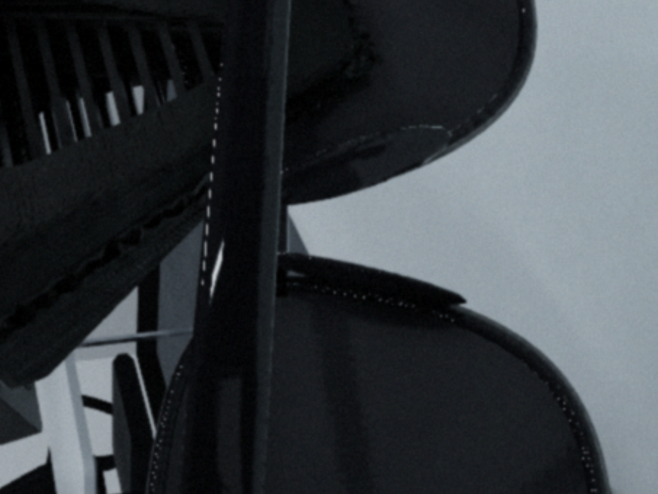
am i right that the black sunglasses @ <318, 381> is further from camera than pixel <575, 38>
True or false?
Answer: False
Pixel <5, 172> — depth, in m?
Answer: Approx. 0.154 m
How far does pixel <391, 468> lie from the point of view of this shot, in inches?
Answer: Approx. 5.8 in
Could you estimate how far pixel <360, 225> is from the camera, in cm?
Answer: Approx. 64.5 cm
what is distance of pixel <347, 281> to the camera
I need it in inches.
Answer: Approx. 6.2 in
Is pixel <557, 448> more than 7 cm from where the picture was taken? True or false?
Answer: True
